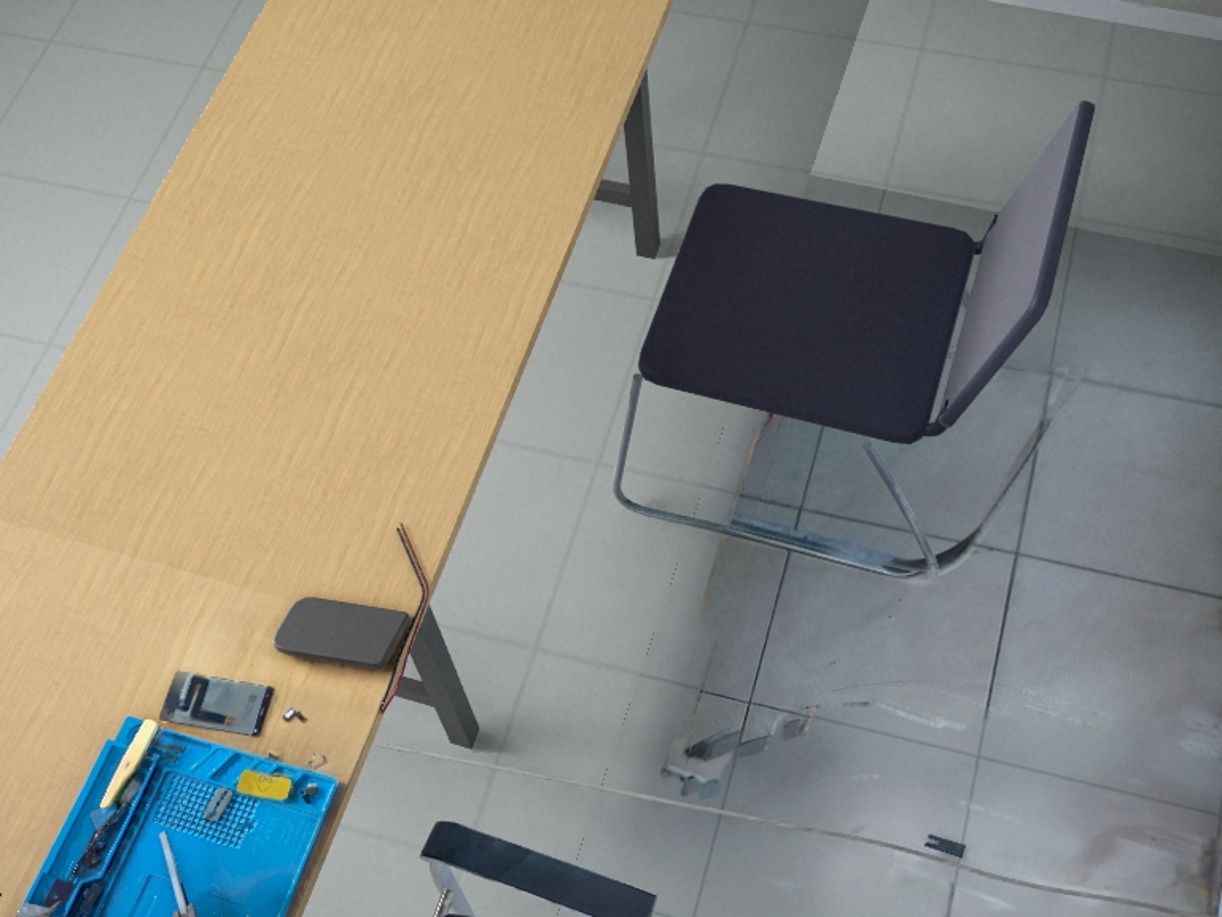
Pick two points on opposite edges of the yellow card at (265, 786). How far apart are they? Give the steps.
Real size ≈ 6.5 cm
Edge pixels: (238, 781), (288, 791)
Apparent size = √((288 - 238)² + (791 - 781)²) = 51 px
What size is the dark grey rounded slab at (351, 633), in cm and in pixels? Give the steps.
Real size ≈ 15.7 cm
Edge pixels: (281, 622), (397, 641)
Apparent size = √((397 - 281)² + (641 - 622)²) = 118 px
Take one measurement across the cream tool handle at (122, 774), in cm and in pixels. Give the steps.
Real size ≈ 11.9 cm
Edge pixels: (105, 808), (152, 721)
Apparent size = √((152 - 105)² + (808 - 721)²) = 99 px
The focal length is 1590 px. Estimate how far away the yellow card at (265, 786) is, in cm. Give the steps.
Distance = focal length · real size / apparent size = 1590 · 6.5 / 51 = 202.6 cm
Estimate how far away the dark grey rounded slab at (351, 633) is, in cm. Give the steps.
Distance = focal length · real size / apparent size = 1590 · 15.7 / 118 = 211.6 cm
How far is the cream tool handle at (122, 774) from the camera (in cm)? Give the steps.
Distance = focal length · real size / apparent size = 1590 · 11.9 / 99 = 191.1 cm
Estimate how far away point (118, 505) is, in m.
2.189
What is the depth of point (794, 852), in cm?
262.4
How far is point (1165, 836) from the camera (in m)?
2.592
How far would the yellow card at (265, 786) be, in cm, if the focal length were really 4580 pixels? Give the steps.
Distance = focal length · real size / apparent size = 4580 · 6.5 / 51 = 583.7 cm
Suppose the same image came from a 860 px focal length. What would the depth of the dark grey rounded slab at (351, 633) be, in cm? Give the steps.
Distance = focal length · real size / apparent size = 860 · 15.7 / 118 = 114.4 cm
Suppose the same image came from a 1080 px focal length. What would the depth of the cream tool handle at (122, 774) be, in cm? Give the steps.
Distance = focal length · real size / apparent size = 1080 · 11.9 / 99 = 129.8 cm
